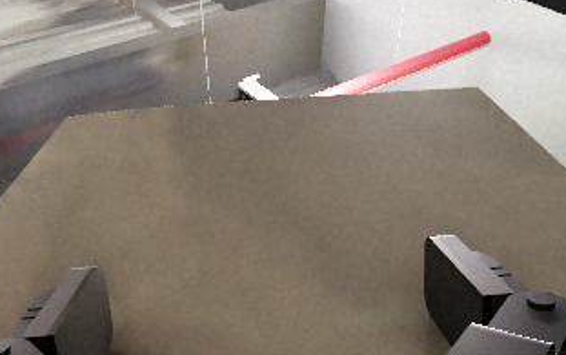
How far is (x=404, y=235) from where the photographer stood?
0.182 m

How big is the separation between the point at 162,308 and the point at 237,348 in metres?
0.028

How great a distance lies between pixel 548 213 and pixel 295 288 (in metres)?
0.093

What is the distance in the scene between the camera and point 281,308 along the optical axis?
0.153 m

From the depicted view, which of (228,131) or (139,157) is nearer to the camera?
(139,157)

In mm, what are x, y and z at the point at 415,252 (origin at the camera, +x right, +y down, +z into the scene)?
(42, 23, 173)

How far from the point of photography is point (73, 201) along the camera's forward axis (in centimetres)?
21.7

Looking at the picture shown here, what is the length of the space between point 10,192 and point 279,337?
14.6 centimetres

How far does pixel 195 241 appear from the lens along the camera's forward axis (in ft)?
0.609

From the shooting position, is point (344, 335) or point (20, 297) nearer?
point (344, 335)

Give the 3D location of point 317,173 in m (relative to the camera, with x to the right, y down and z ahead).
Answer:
(0.014, -0.001, 0.224)

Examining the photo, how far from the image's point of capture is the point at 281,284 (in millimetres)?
163

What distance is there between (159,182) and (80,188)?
0.033 m

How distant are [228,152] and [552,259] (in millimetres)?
138

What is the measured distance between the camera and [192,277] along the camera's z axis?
0.551 feet

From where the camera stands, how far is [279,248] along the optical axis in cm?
17.9

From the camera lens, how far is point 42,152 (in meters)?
0.264

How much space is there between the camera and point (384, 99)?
298mm

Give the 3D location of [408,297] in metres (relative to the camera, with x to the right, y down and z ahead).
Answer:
(0.035, 0.034, 0.154)

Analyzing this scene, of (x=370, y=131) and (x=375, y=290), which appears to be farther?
(x=370, y=131)

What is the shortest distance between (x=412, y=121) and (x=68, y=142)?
168 millimetres

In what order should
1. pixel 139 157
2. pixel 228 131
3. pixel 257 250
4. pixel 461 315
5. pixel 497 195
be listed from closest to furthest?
1. pixel 461 315
2. pixel 257 250
3. pixel 497 195
4. pixel 139 157
5. pixel 228 131

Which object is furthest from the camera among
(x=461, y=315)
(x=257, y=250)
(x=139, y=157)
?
(x=139, y=157)
